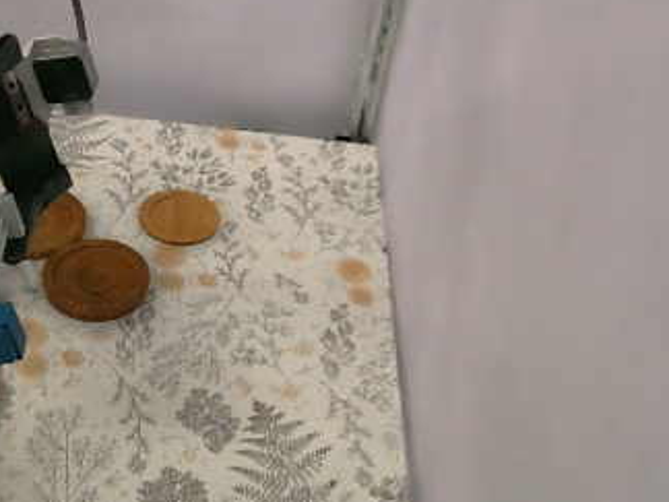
Is point [533, 3] nearer to the point the photo was taken from than point [349, 108]? Return a boolean.
=> True
How distant is point [603, 339] from the light brown coaster at [182, 222]? Report lengths in inches. Answer in a sentence.
=> The direct distance between the light brown coaster at [182, 222] and point [603, 339] works out to 25.7in.
Distance of point [603, 339] from the lens? Report lengths in inches. Answer in a sentence.
=> The photo places point [603, 339] at a depth of 21.5in.
Point [632, 75] and the light brown coaster at [182, 222]: which of them is farther from the lens? Answer in a sentence.
=> Between point [632, 75] and the light brown coaster at [182, 222], the greater distance from the camera belongs to the light brown coaster at [182, 222].
What is the true 3D distance from point [349, 108] to point [632, 75]? Report lengths in inches. Answer in a sentence.
=> The estimated distance from point [632, 75] to point [349, 108] is 31.7in.
